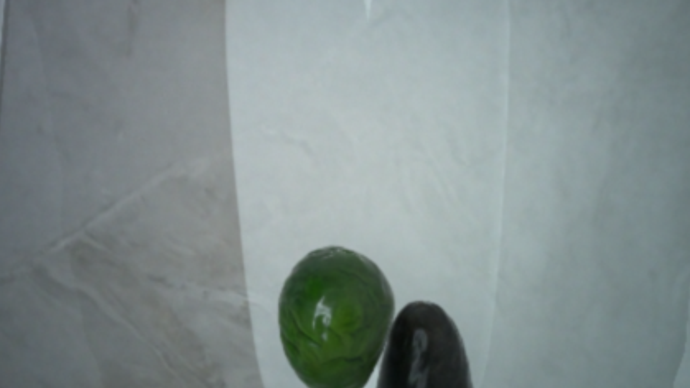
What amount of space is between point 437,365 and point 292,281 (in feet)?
0.275

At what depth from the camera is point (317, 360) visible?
193 millimetres

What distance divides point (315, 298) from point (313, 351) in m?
0.024

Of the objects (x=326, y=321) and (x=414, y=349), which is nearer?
(x=326, y=321)

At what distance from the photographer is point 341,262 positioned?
20.0 cm

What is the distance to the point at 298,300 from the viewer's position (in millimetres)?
195

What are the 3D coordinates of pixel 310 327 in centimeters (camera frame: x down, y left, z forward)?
(6.1, 1.5, 19.0)

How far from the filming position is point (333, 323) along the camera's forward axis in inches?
7.37

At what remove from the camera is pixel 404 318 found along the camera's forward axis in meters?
0.222

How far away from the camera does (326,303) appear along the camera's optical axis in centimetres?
18.9

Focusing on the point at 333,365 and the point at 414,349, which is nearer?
the point at 333,365

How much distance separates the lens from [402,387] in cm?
21.3

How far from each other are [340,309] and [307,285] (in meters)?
0.019

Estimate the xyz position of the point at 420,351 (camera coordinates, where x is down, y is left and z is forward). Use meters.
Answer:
(0.079, -0.038, 0.211)

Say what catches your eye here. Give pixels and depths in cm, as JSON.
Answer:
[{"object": "green fruit", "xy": [333, 334], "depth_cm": 18.8}]

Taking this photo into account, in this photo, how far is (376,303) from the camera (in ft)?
0.637
